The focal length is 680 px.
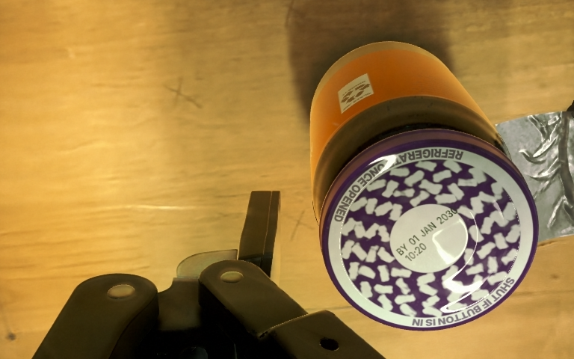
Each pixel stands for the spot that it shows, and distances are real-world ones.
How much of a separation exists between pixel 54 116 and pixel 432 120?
200 mm

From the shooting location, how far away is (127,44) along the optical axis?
0.319 m

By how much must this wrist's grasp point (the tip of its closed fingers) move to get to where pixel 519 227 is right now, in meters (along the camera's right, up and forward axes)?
(0.033, -0.004, 0.029)

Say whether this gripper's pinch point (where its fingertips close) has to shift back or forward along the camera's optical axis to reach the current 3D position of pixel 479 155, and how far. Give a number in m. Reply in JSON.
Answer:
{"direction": "forward", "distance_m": 0.021}

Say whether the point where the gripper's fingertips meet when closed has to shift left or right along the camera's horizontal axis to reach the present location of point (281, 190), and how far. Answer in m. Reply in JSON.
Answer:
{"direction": "left", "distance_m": 0.039}

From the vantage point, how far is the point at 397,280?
21.4 centimetres

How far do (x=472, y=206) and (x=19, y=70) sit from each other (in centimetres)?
22.7

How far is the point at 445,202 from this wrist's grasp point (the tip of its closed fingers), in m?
0.031

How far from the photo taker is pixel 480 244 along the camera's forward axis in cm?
20.9

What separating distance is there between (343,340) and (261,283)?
0.078 ft

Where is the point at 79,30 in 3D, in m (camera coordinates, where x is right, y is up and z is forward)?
(-0.096, 0.069, 0.317)

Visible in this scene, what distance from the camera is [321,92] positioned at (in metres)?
0.296

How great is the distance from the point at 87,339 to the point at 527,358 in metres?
0.332

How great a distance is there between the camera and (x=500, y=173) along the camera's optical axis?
19.7 centimetres

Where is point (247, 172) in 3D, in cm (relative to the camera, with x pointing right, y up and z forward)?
(-2.0, 0.4, 34.2)

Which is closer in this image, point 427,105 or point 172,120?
point 427,105

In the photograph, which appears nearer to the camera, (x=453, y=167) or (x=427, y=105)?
(x=453, y=167)

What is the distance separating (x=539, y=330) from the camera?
0.375m

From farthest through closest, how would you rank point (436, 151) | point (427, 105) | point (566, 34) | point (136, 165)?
point (136, 165)
point (566, 34)
point (427, 105)
point (436, 151)

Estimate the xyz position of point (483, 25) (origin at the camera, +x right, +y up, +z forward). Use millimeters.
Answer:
(90, 71, 312)

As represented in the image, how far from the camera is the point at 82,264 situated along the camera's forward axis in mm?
365

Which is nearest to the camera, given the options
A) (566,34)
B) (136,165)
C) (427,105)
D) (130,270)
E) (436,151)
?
(436,151)

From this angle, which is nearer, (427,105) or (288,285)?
(427,105)

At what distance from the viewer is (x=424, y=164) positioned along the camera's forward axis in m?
0.197

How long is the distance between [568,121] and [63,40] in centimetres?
24.1

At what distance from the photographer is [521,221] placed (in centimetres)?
20.3
